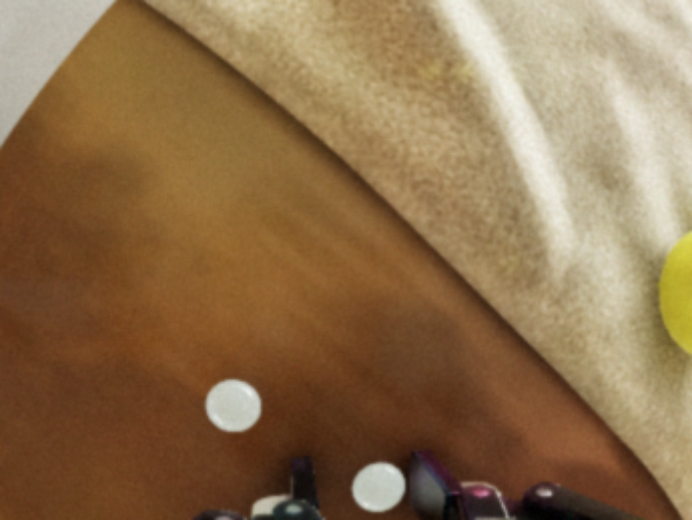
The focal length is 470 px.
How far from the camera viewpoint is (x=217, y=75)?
0.159 metres

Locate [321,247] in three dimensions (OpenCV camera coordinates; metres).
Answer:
(-0.008, -0.004, 0.161)

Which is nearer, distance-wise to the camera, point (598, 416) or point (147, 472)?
point (147, 472)

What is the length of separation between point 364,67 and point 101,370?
0.142 m

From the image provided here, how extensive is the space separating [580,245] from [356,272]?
0.085 metres

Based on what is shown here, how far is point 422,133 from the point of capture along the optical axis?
0.513ft

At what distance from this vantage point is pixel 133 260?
0.501 ft

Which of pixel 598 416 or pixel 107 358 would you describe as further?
pixel 598 416

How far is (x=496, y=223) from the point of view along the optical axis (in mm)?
158

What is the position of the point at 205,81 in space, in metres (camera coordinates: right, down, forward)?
(-0.049, -0.066, 0.158)

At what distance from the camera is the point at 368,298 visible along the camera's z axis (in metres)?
0.162

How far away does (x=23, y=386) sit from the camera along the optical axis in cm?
14.5

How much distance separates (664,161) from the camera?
0.169 metres

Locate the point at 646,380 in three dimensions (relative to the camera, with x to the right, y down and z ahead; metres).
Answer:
(0.125, 0.045, 0.163)

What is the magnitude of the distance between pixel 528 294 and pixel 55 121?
186 millimetres

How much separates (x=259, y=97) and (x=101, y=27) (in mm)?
73

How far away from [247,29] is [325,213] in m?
0.072

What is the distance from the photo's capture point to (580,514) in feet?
0.329

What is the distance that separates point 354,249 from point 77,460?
0.131m

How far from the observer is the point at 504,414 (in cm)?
16.7
